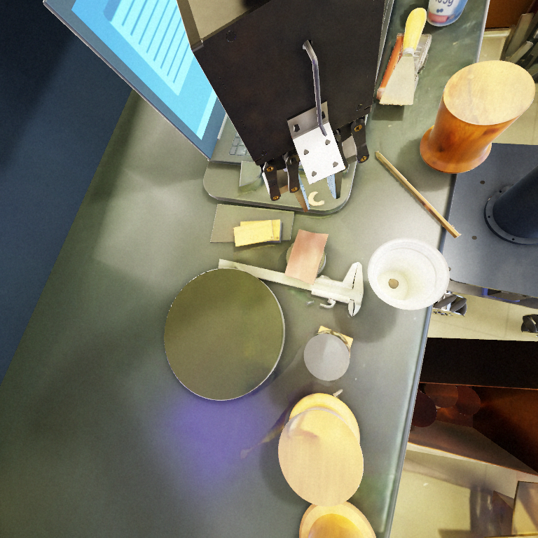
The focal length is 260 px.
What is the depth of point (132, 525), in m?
0.374
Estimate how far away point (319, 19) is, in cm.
12.2
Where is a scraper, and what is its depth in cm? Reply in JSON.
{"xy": [405, 87], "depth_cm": 39.8}
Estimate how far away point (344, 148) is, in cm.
24.4
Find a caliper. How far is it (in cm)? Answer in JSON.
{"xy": [326, 286], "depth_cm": 37.9}
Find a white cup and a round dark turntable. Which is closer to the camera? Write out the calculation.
White cup: pixel (417, 283), depth ≈ 32.2 cm
Round dark turntable: pixel (231, 356), depth ≈ 37.5 cm
Comparison: 32.2 < 37.5
Closer: white cup
